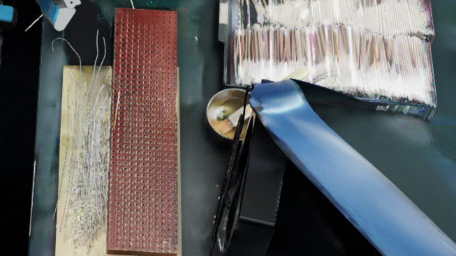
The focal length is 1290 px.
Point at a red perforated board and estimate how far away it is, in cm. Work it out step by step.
Location: (135, 214)
Endpoints: (111, 131), (177, 133)
Size in pixels = sqrt((177 - 111)^2 + (133 - 131)^2) = 66 px
Physical size: about 7.6 cm
Depth = focal length * physical size / size in pixels = 1290 * 7.6 / 66 = 148.5 cm
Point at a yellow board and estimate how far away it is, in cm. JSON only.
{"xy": [80, 252], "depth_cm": 140.3}
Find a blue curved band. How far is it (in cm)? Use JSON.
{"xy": [371, 208], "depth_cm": 124.6}
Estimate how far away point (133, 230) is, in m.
1.409
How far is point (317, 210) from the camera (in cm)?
130.6
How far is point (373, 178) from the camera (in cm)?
125.9
